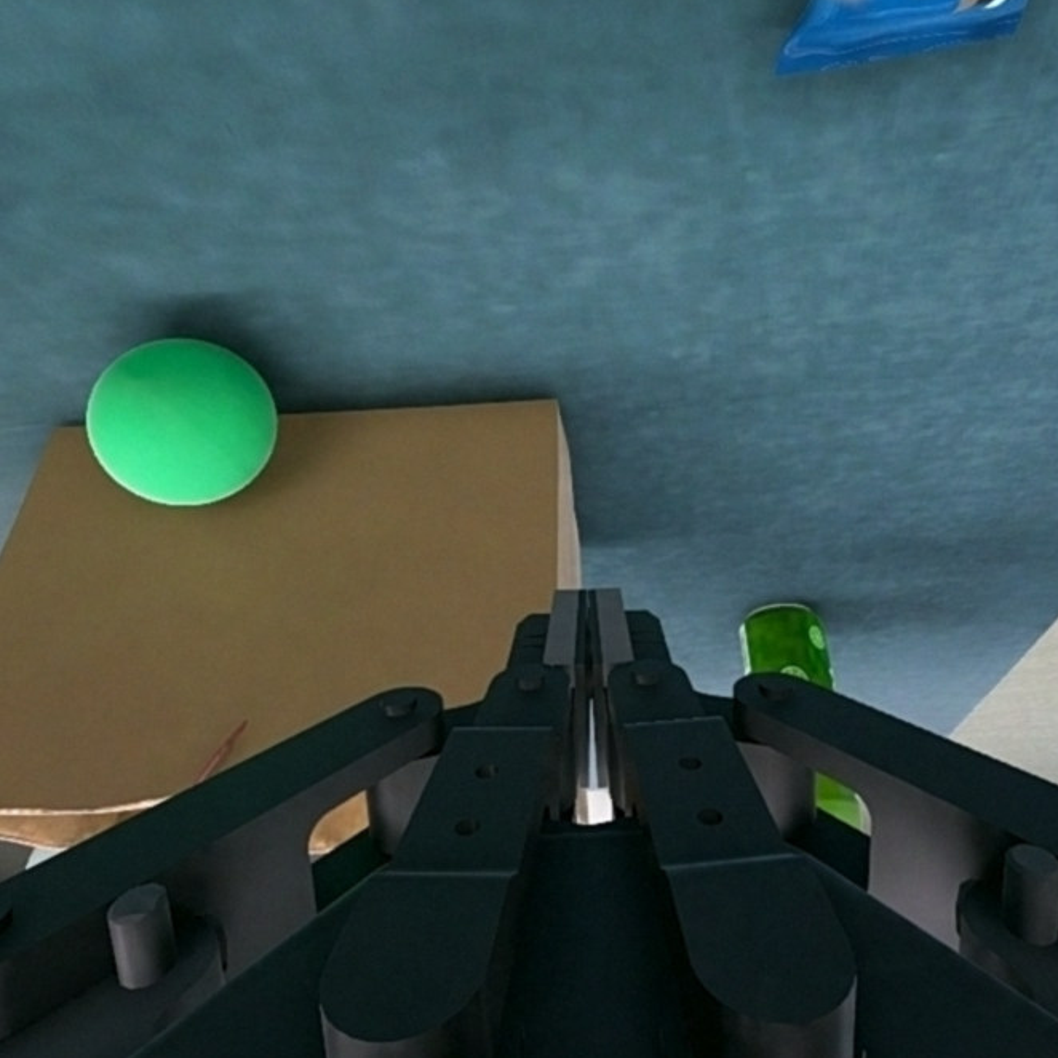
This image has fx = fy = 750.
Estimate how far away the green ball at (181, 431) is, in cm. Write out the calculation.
Physical span ≈ 6.1 cm
Edge pixels: (181, 338), (181, 504)
Apparent span = 504 - 338 = 166 px
Distance = focal length × physical span / apparent span = 750 × 6.1 / 166 = 27.6 cm
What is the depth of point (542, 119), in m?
0.226
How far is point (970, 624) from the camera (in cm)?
53.5
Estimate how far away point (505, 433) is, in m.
0.317
